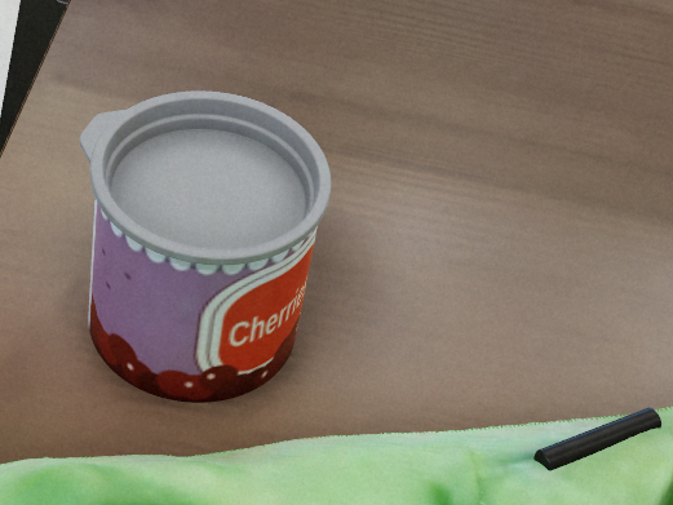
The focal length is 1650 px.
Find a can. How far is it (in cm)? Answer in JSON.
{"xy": [167, 244], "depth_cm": 38.0}
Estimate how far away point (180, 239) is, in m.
0.395
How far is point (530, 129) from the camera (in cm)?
51.7
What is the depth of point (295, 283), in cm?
40.8
